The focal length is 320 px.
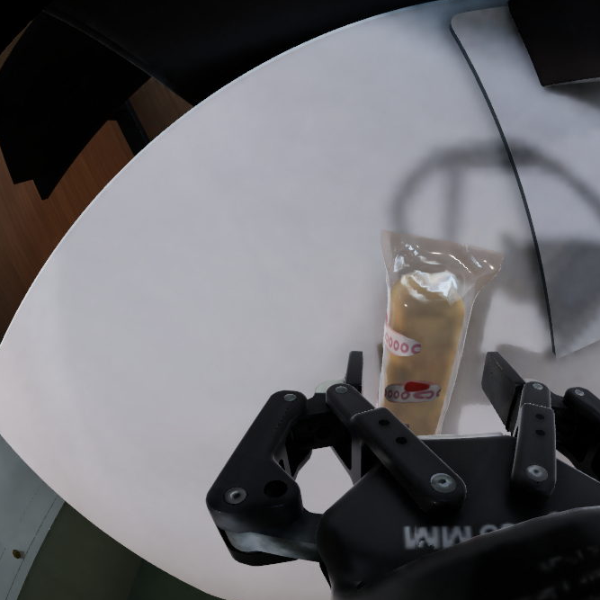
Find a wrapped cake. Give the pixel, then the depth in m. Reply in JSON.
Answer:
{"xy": [447, 281], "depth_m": 0.123}

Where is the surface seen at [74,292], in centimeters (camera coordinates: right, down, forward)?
(-16.9, -1.2, 20.0)

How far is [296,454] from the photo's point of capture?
0.110 meters

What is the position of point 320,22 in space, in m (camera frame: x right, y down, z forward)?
(0.002, -0.137, 0.117)

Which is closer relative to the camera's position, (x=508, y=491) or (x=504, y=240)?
(x=508, y=491)

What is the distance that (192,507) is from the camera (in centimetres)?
30.2

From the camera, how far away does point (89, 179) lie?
3.131 feet

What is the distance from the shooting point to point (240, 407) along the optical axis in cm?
21.3

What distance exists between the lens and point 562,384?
6.23 inches

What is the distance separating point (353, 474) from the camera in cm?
9.6

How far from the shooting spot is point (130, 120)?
2.525ft

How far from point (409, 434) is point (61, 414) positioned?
37.1 centimetres

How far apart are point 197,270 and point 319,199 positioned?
0.078 meters

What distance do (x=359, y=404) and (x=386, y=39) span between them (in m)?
0.158

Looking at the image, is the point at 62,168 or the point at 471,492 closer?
the point at 471,492

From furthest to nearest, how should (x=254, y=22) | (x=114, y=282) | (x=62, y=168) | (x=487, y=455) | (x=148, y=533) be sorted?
(x=62, y=168)
(x=148, y=533)
(x=114, y=282)
(x=254, y=22)
(x=487, y=455)

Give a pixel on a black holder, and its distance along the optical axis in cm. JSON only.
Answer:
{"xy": [560, 58], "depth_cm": 7.7}

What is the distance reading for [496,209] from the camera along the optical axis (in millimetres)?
131

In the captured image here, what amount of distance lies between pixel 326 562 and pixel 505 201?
6.35 inches
